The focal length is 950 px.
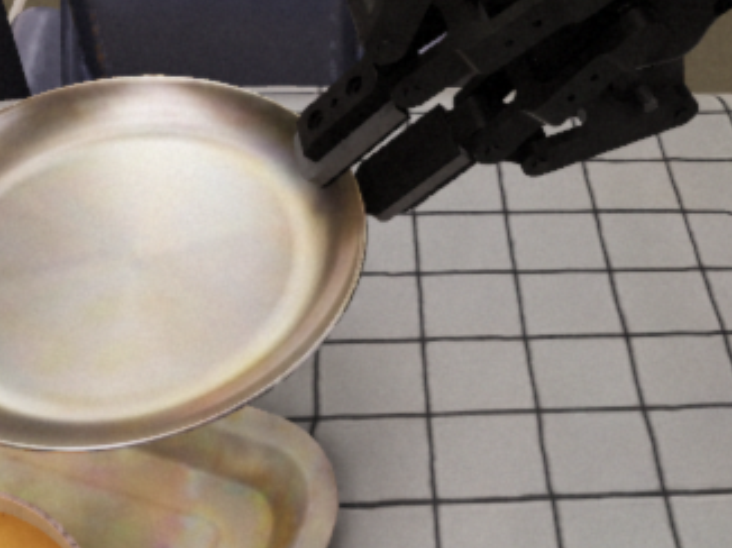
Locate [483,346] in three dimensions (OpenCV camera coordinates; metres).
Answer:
(0.054, 0.032, 0.433)

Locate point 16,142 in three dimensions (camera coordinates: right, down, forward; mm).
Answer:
(-112, -43, 314)

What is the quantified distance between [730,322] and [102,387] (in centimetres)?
30.2

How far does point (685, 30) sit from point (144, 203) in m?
0.173

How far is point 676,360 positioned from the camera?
0.430 m

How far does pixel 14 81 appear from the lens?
2.568 ft

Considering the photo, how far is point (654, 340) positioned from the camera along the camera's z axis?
1.431 ft

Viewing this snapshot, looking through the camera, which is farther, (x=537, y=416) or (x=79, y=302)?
(x=537, y=416)

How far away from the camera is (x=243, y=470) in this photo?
38.9cm

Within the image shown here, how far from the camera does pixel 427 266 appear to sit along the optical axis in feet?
1.516

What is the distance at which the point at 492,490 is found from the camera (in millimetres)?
392

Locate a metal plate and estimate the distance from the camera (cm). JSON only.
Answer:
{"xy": [140, 266], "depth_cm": 28.8}

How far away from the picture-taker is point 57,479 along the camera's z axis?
0.390 m

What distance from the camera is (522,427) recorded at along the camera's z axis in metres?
0.408

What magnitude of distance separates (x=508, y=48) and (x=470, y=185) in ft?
0.825

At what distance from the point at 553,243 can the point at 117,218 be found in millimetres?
242
